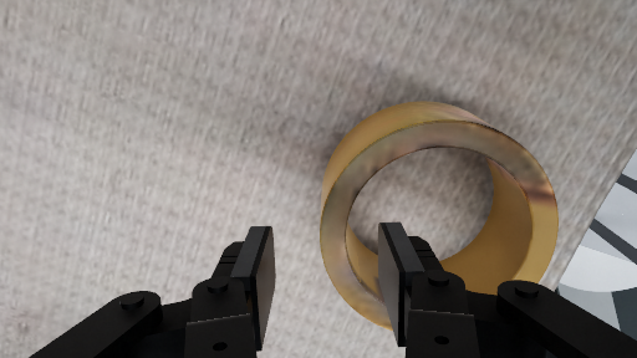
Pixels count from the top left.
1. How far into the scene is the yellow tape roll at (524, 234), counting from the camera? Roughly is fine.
It's roughly 20 cm from the lens.
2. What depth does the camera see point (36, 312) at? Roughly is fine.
I'd estimate 27 cm.
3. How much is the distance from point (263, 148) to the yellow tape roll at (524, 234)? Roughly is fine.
About 12 cm.
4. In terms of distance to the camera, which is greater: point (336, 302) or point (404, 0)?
Point (336, 302) sits farther back.
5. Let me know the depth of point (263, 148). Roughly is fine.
Point (263, 148) sits about 23 cm away.
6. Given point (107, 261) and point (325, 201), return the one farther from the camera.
That would be point (107, 261).
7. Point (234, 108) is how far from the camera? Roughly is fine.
Roughly 23 cm.
